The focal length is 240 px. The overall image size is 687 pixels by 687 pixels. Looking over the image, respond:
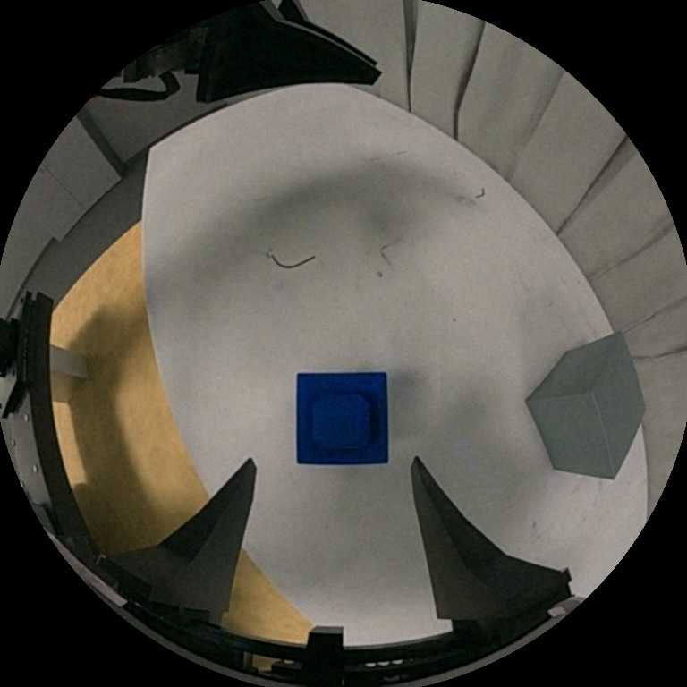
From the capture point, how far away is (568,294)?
0.208 metres

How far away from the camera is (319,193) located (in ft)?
0.786

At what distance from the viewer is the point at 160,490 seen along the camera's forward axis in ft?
0.588

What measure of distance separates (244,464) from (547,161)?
0.448 metres

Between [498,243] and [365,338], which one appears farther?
[498,243]

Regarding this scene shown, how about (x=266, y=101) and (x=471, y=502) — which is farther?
(x=266, y=101)

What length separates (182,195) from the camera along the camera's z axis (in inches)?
9.96

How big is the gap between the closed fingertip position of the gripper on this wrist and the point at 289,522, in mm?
108

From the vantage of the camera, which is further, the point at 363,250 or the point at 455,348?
the point at 363,250

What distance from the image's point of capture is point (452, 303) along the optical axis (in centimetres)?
20.3

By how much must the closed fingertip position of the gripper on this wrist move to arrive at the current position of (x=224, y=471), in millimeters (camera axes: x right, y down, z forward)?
(-95, 48, 63)

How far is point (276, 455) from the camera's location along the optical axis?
171 mm

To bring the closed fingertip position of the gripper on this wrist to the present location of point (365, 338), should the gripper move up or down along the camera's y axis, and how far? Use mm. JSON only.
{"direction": "up", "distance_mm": 63}

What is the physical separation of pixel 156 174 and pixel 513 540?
0.748 meters

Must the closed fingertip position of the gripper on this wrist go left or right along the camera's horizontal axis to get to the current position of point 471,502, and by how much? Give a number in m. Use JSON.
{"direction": "right", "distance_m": 0.115}

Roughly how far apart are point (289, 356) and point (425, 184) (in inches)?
10.23

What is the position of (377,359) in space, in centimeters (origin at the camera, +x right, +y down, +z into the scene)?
(2.7, 1.2, 19.0)

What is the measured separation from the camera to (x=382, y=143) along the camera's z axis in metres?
0.273

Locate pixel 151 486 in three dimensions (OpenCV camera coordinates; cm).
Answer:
(-21.7, 16.1, 18.0)

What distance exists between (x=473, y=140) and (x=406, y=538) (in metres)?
0.533

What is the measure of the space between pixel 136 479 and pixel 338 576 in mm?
247

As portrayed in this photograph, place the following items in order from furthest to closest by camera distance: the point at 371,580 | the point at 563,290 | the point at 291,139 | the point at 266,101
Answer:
the point at 266,101, the point at 291,139, the point at 563,290, the point at 371,580

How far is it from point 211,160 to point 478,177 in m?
0.415

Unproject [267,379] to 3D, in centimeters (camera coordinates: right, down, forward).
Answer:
(-6.1, 2.9, 18.7)

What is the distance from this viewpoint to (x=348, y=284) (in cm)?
20.8

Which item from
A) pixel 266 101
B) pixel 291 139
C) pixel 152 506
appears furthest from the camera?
pixel 266 101

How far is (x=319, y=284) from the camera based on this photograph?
208 mm
